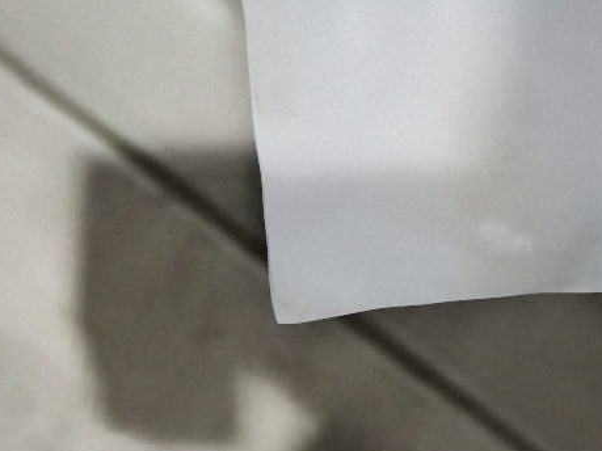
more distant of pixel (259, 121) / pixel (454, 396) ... pixel (454, 396)
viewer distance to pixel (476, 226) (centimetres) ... 16.9
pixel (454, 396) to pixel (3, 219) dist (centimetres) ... 9.8
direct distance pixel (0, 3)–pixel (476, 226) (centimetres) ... 9.7
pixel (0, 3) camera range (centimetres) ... 16.4
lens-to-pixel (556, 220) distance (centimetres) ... 16.8
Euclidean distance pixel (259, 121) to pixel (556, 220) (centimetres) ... 5.9
